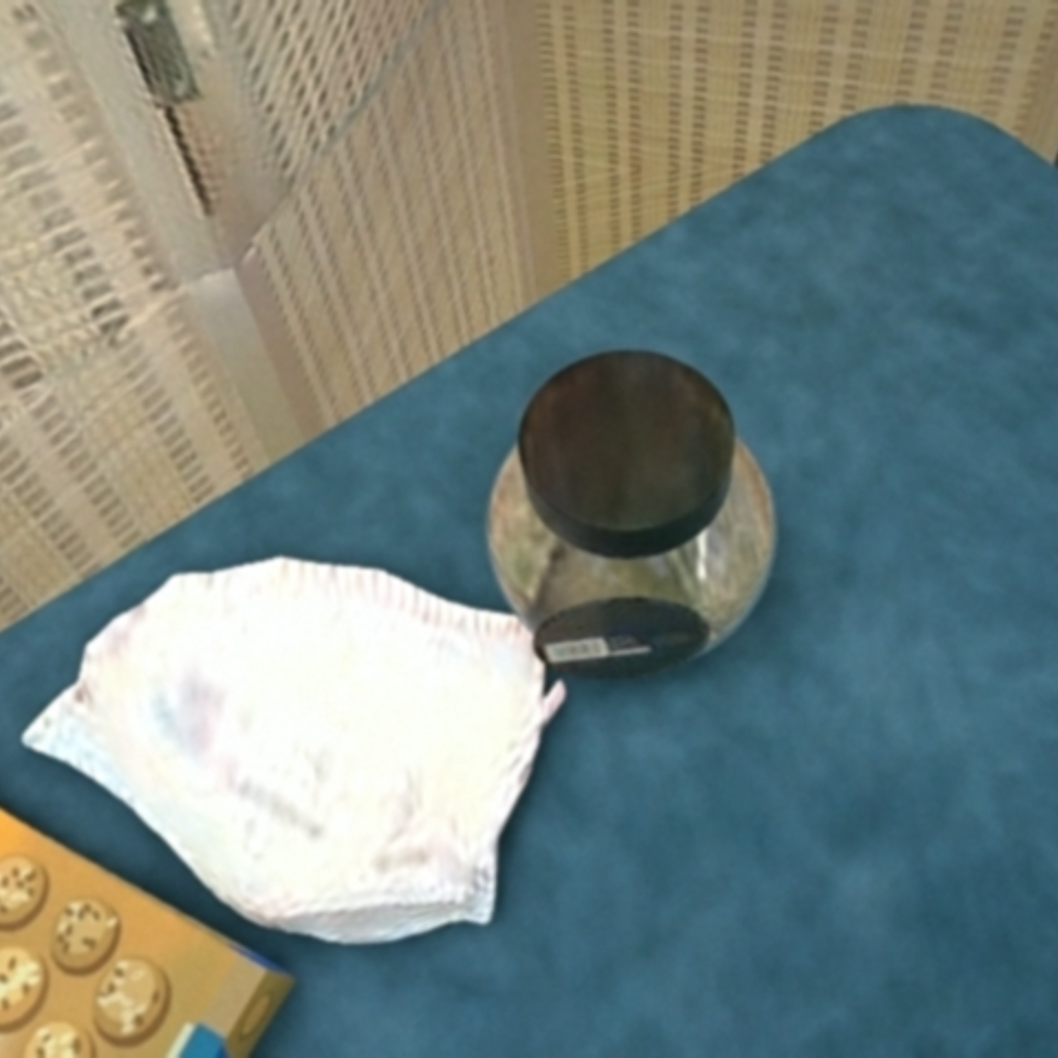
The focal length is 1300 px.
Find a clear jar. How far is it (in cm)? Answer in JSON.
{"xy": [666, 627], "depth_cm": 41.1}
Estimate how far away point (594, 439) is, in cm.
39.1
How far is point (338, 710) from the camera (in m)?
0.431
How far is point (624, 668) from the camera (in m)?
0.435
